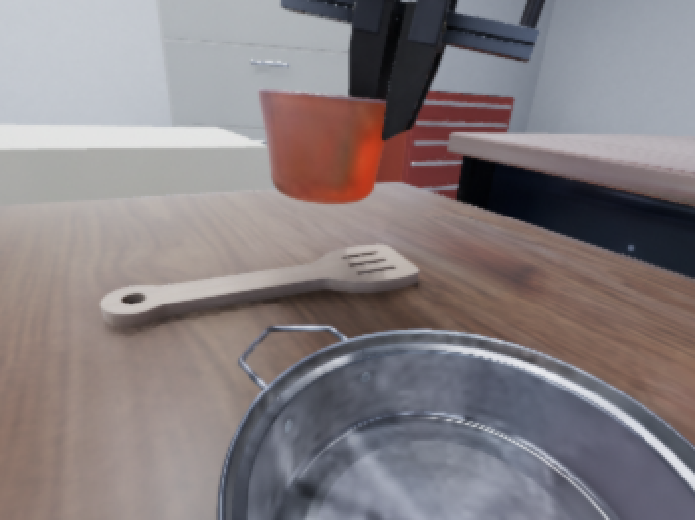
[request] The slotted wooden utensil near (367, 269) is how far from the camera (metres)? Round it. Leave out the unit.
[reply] 0.22
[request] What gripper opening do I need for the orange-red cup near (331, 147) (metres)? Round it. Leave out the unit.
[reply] 0.05
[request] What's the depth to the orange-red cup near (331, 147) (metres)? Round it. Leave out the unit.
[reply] 0.16
